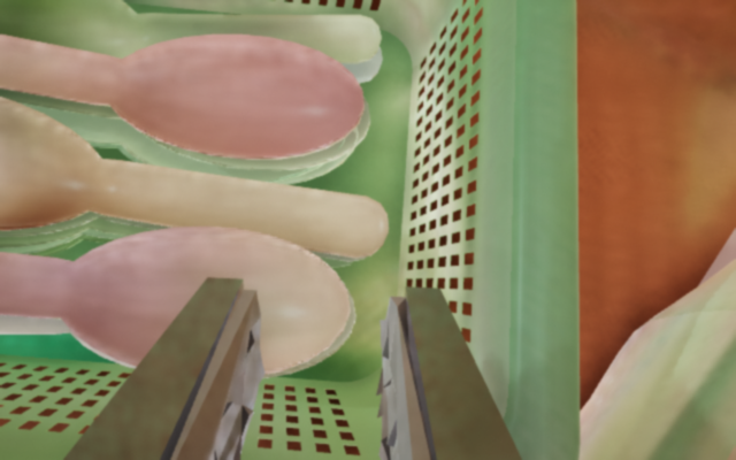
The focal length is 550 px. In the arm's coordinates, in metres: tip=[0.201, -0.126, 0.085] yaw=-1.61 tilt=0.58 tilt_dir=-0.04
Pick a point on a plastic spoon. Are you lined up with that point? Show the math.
Plastic spoon: at (269, 87)
Going straight down, the gripper lands at: (327, 347)
Error right in the image ≈ -0.017 m
Error up in the image ≈ 0.060 m
Image right, in the arm's axes = (cos(yaw), sin(yaw)) = (cos(-1.61), sin(-1.61)) = (-0.039, -0.999)
Image up, in the arm's axes = (-sin(yaw), cos(yaw)) = (0.999, -0.039)
Move = error right × image right + error up × image up = -0.017 × (-0.039, -0.999) + 0.060 × (0.999, -0.039) = (0.061, 0.015) m
New position = tip + move = (0.201, -0.126) + (0.061, 0.015) = (0.262, -0.111) m
Length of the move = √(0.061² + 0.015²) = 0.063 m
Lined up (within 0.02 m)? 0.063 ≥ 0.02, so no
